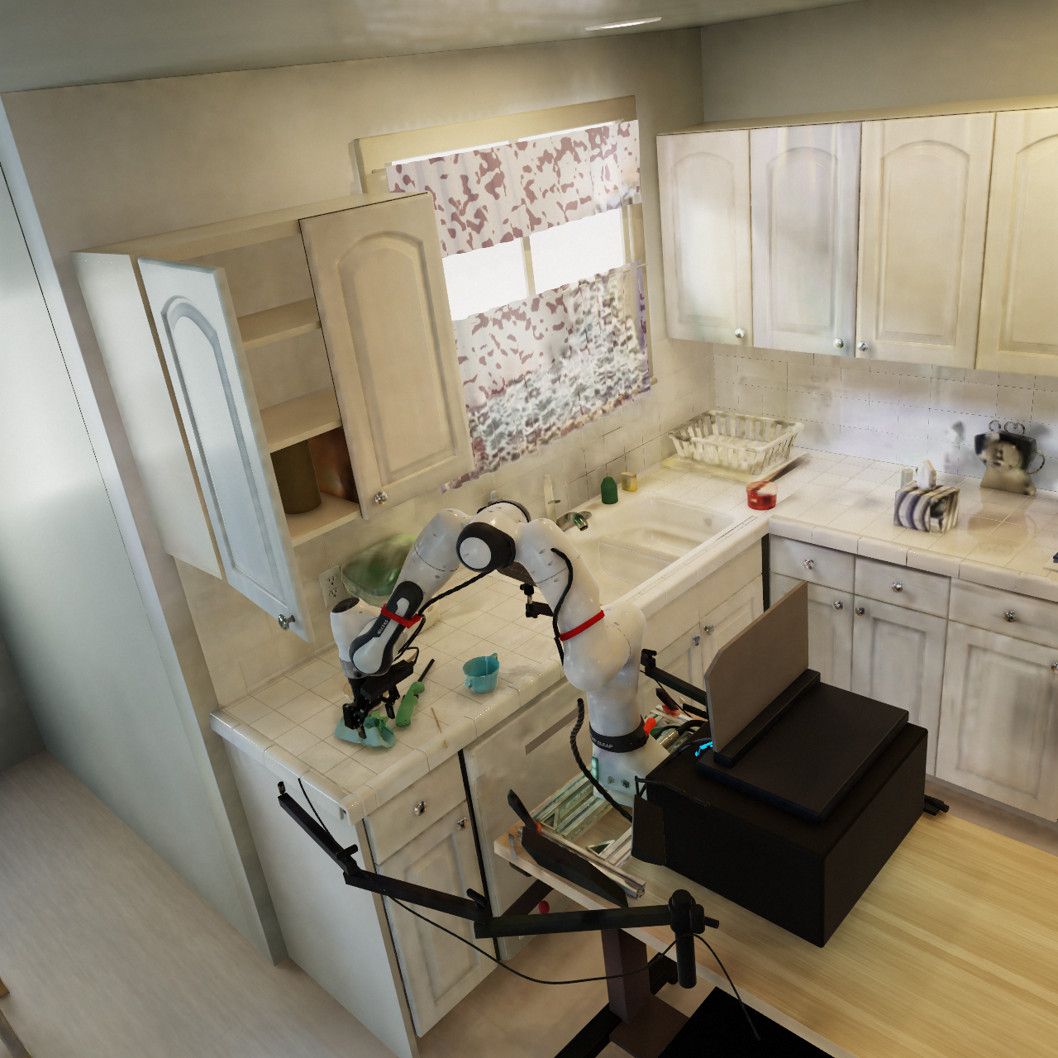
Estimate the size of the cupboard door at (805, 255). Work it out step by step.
Real size: about 71.0 cm
Edges: (805, 125), (805, 351)
Apparent size = 351 - 125 = 226 px
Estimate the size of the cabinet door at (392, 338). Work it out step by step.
Real size: about 72.7 cm
Edges: (364, 205), (425, 492)
Apparent size = sqrt((425 - 364)^2 + (492 - 205)^2) = 293 px
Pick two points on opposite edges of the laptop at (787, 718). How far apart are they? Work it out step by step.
Real size: about 33.8 cm
Edges: (725, 644), (847, 791)
Apparent size = sqrt((847 - 725)^2 + (791 - 644)^2) = 191 px
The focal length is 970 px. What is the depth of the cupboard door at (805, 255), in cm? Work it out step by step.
Distance = focal length * real size / apparent size = 970 * 71.0 / 226 = 304.7 cm
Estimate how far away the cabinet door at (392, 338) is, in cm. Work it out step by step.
Distance = focal length * real size / apparent size = 970 * 72.7 / 293 = 240.7 cm
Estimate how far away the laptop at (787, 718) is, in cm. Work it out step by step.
Distance = focal length * real size / apparent size = 970 * 33.8 / 191 = 171.7 cm
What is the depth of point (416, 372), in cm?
243.9
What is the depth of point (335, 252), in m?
2.199
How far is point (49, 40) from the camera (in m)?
1.093
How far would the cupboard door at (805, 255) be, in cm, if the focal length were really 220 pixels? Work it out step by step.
Distance = focal length * real size / apparent size = 220 * 71.0 / 226 = 69.1 cm
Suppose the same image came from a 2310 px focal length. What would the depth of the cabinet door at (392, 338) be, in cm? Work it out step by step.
Distance = focal length * real size / apparent size = 2310 * 72.7 / 293 = 573.2 cm
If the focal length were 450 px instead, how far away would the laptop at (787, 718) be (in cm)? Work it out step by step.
Distance = focal length * real size / apparent size = 450 * 33.8 / 191 = 79.6 cm
